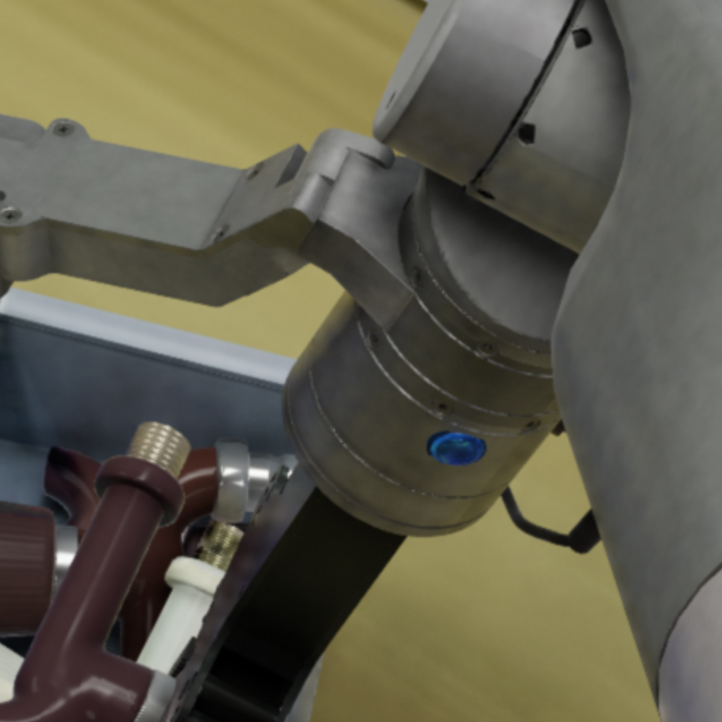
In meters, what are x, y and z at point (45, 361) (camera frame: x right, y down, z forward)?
(-0.092, 0.000, 1.076)

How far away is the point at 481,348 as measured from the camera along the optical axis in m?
0.80

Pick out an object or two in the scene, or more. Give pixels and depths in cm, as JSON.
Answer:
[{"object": "maroon faucet", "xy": [52, 706], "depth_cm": 94.7}]

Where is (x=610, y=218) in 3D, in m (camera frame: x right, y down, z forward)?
(0.047, -0.027, 0.695)

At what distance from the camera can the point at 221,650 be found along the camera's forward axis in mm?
908

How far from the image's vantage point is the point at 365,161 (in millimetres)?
817

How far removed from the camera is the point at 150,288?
0.84m

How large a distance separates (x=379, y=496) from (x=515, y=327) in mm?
67

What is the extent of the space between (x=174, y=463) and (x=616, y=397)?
33.5 cm

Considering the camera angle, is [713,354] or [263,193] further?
[263,193]

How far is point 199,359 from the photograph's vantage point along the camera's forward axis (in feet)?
3.48

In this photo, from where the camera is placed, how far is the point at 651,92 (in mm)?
693

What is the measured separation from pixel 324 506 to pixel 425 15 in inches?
5.05

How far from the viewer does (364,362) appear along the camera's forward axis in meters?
0.82

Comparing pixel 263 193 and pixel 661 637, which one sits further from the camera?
pixel 263 193

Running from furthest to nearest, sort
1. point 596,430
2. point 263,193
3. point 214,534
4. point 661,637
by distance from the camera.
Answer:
point 214,534 > point 263,193 > point 596,430 > point 661,637

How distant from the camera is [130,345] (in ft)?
3.48

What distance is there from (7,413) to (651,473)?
483 millimetres
